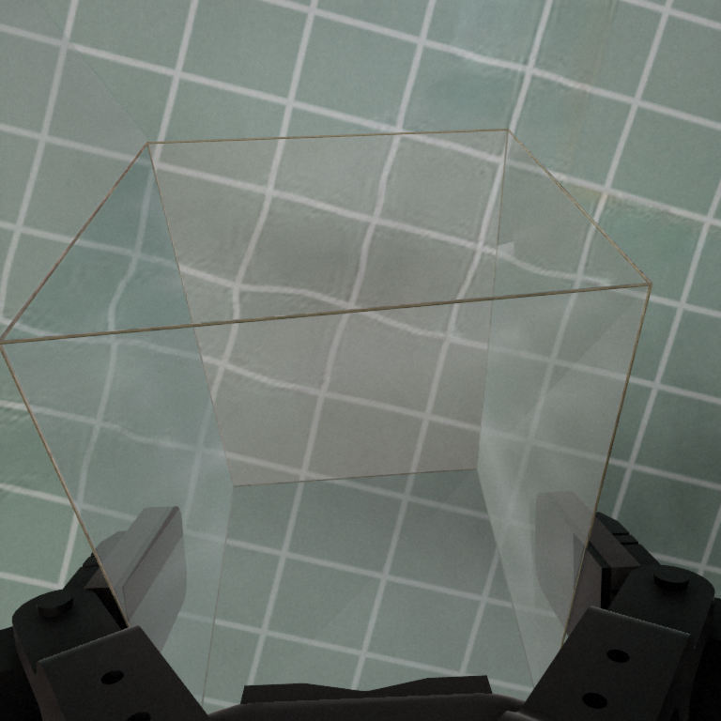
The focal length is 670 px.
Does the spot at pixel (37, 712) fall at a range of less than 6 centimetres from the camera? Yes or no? No
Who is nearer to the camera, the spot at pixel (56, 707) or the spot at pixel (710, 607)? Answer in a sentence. The spot at pixel (56, 707) is nearer.
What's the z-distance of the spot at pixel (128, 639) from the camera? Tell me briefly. Maybe 8.4 centimetres.
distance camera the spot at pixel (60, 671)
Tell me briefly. About 7.8 centimetres from the camera.
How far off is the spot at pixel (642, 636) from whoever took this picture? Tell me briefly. Approximately 8.1 centimetres.
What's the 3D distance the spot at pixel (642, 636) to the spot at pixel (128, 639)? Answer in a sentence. They're about 6.3 centimetres apart.
